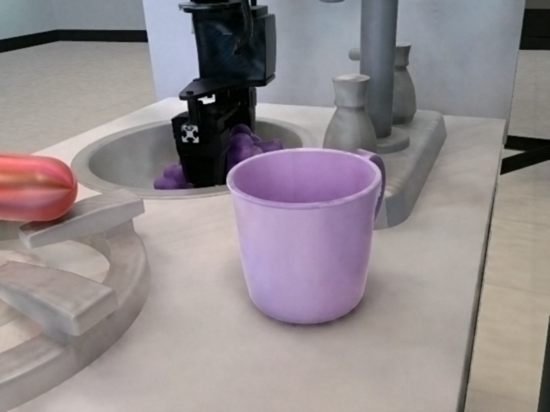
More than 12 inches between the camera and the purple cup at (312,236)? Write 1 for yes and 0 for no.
0
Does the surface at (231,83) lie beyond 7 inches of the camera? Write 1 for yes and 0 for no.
1
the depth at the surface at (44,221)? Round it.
8 inches
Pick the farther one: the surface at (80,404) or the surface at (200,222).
the surface at (200,222)
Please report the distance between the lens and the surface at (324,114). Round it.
17 inches
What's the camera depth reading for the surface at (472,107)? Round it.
15 inches
